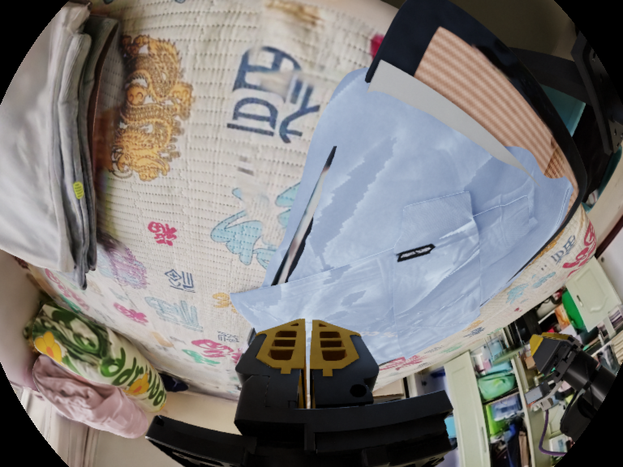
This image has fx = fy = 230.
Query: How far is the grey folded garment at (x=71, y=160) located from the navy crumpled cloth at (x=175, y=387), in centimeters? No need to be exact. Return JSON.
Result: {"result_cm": 157}
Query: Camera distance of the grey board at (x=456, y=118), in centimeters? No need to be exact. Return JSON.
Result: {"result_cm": 16}
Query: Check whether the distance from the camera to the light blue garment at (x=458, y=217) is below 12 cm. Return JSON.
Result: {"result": false}
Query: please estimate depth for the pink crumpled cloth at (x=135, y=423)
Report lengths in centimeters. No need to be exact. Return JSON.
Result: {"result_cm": 64}
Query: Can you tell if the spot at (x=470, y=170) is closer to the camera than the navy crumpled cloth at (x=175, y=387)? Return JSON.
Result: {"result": true}
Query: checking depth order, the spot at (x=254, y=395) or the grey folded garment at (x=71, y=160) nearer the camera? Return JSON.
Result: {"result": "spot at (x=254, y=395)"}
